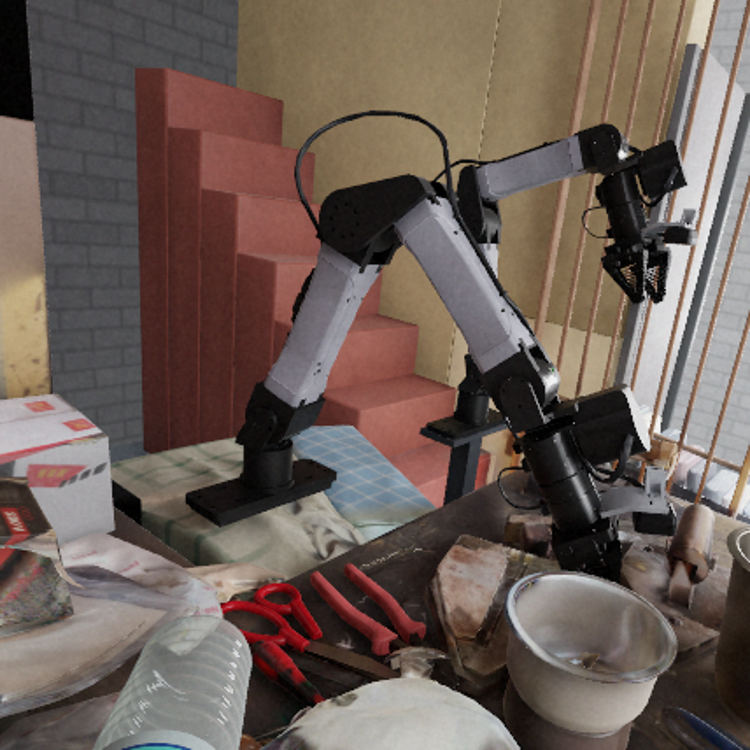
### Please estimate how far the pink handled pliers @ (379, 636) lies from the round metal container @ (586, 689).
Roughly 204mm in a straight line.

### Please estimate how far the red handled scissors @ (358, 663) lies from the clear plastic water bottle @ (197, 665).
Roughly 178mm in a straight line.

### Width across the round metal container @ (586, 689), please.
I'd estimate 114mm.

### For this image, determine the depth of the clear plastic water bottle @ (197, 665).
It's roughly 396mm from the lens.

